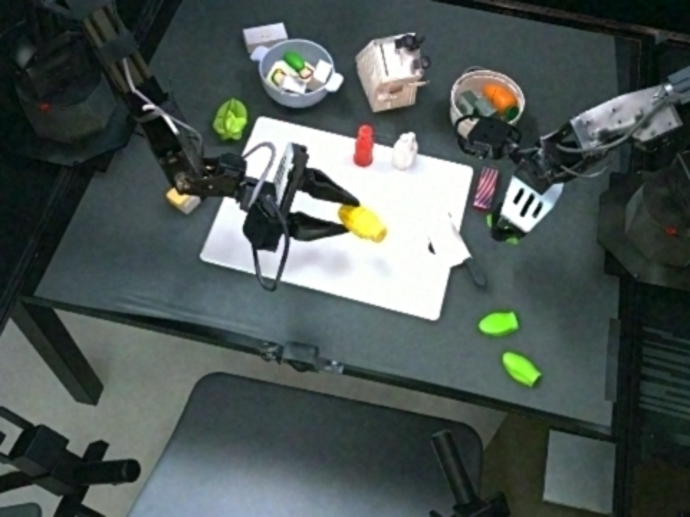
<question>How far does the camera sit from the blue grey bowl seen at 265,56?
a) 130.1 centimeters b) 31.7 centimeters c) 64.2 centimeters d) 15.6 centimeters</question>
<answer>a</answer>
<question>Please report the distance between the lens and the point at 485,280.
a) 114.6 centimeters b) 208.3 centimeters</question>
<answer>a</answer>
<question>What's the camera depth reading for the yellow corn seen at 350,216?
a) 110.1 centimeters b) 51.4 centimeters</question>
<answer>a</answer>
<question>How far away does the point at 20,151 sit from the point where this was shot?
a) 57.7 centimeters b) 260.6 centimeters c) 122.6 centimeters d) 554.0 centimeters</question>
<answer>c</answer>
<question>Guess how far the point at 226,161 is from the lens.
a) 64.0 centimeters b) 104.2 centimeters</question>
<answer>b</answer>
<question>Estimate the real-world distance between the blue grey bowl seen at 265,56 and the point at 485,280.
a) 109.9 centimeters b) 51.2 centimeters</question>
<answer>b</answer>
